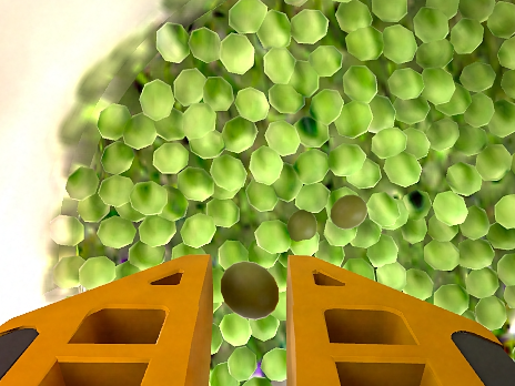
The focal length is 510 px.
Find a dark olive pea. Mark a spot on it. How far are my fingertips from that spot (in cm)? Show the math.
Where the fingertips would meet: pixel (249, 271), depth: about 9.5 cm
Dark olive pea: pixel (243, 290), depth: about 8.9 cm
Forward = object depth - fingertip depth = 8.9 - 9.5 = -0.6 cm
Right of the fingertips: about -0.1 cm
Down from the fingertips: about 0.2 cm
Straight-line distance = sqrt(forward^2 + right^2 + down^2) = sqrt((-0.6)^2 + (-0.1)^2 + 0.2^2) = 0.6 cm
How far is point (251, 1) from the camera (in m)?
0.145
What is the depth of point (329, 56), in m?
0.146
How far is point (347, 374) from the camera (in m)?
0.060
